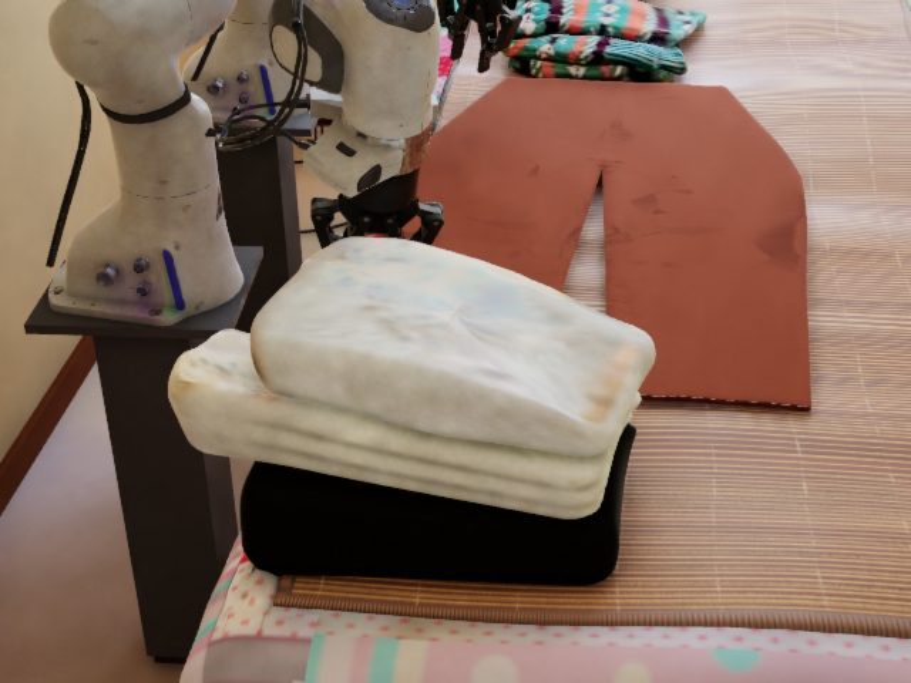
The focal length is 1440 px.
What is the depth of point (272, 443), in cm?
124.8
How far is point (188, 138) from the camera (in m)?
1.557
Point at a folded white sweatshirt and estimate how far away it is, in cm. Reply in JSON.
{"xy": [530, 336], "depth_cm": 128.2}
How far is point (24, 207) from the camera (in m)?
2.294
